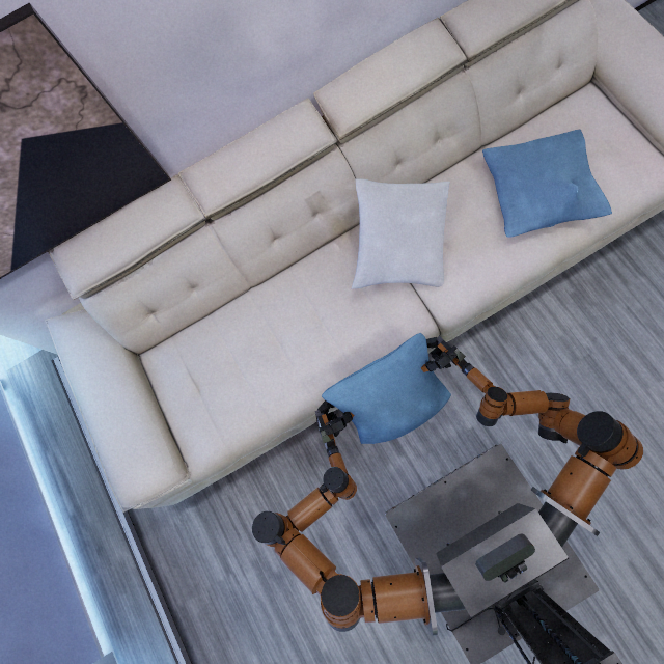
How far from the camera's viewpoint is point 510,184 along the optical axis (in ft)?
7.148

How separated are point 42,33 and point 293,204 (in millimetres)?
1021

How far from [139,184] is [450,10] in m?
1.426

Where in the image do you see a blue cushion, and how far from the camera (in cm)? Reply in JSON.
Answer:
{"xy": [375, 399], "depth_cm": 193.3}

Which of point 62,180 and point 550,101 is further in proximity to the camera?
point 550,101

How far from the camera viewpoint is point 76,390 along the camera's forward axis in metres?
2.188

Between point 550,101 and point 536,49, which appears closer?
point 536,49

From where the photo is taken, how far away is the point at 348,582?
1599 mm

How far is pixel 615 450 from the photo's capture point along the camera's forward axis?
1.603 metres

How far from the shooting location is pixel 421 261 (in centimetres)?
211.8

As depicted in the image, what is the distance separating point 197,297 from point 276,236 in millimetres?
434

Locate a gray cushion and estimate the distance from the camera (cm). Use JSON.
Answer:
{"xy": [400, 238], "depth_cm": 205.5}

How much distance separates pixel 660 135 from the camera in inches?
86.59

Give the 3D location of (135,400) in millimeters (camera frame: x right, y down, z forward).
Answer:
(-830, 291, 2188)

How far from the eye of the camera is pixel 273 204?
83.64 inches

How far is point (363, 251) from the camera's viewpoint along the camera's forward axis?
80.77 inches

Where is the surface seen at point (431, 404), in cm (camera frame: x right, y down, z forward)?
(39.8, 28.9, 208.2)

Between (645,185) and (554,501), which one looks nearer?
(554,501)

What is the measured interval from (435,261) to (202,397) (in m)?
1.142
